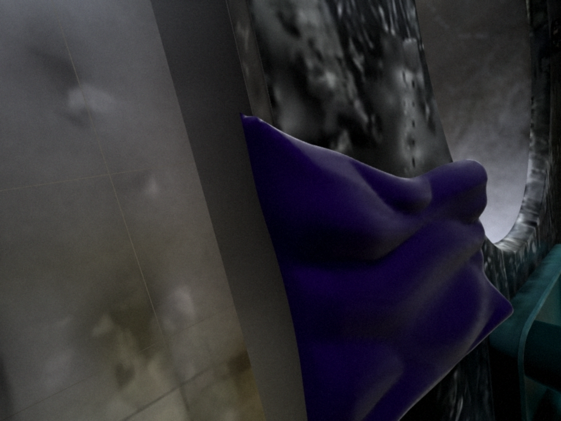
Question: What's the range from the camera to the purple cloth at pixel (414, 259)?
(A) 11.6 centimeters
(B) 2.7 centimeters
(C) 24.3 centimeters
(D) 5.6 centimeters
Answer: (A) 11.6 centimeters

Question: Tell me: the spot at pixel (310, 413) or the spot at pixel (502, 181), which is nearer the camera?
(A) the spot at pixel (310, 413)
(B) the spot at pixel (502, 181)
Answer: (A) the spot at pixel (310, 413)

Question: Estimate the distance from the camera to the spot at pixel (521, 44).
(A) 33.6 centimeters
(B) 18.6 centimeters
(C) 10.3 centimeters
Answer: (A) 33.6 centimeters

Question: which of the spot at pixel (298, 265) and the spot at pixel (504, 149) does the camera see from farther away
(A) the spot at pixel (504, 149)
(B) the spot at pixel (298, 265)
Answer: (A) the spot at pixel (504, 149)

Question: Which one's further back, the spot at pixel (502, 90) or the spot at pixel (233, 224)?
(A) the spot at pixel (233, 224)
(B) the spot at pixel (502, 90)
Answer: (B) the spot at pixel (502, 90)

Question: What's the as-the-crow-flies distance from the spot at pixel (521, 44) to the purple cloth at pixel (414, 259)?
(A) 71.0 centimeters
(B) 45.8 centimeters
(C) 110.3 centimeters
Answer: (B) 45.8 centimeters

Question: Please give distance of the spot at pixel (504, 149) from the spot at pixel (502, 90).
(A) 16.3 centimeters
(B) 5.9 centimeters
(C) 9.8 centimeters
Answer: (C) 9.8 centimeters

